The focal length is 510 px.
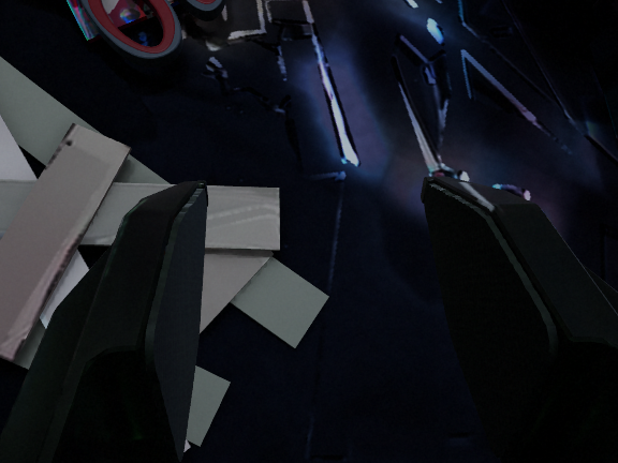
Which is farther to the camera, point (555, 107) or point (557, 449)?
point (555, 107)

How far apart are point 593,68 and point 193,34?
9.55 inches

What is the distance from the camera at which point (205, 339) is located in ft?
0.807

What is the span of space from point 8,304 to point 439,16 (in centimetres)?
28.9

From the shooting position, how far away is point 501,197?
8.2 cm

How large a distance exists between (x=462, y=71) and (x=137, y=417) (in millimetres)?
299

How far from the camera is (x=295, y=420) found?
0.794ft

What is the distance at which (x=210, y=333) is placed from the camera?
0.810 ft

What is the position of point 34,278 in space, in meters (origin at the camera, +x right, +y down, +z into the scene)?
(-0.126, 0.022, 0.227)

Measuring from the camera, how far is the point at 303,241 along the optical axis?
26.7cm

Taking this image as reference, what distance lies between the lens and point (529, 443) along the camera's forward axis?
0.069 m

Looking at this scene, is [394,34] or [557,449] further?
[394,34]

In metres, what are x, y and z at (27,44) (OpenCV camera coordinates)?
(-0.157, -0.105, 0.275)

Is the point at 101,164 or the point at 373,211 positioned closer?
the point at 101,164

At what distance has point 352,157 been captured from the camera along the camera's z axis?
285mm

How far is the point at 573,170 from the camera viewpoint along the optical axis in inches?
11.94

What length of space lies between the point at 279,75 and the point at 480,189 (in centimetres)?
22.4
